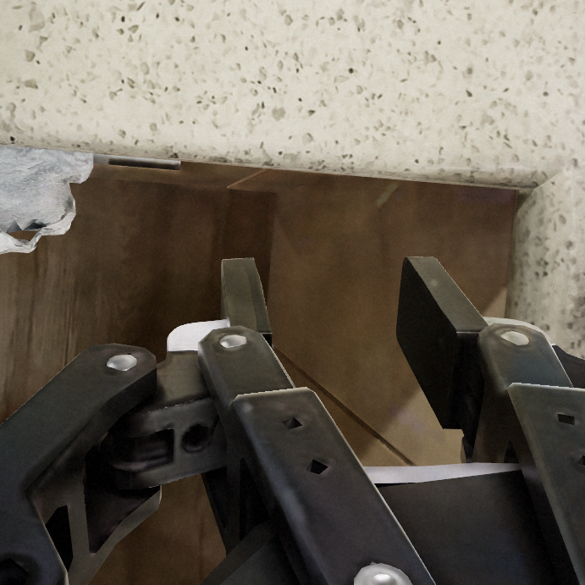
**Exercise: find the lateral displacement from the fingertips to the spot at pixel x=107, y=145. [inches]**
left: 2.6 inches

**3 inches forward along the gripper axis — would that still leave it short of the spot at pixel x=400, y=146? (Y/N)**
Y

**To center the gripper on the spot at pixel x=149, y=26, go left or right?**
left

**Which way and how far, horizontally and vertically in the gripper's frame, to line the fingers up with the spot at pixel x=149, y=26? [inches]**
left: 1.9 inches / up: 1.8 inches

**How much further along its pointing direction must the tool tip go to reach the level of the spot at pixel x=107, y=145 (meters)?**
approx. 0.151 meters

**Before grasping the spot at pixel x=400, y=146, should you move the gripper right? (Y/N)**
Y

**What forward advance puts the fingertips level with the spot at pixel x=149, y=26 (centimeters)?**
approx. 16.4 centimeters

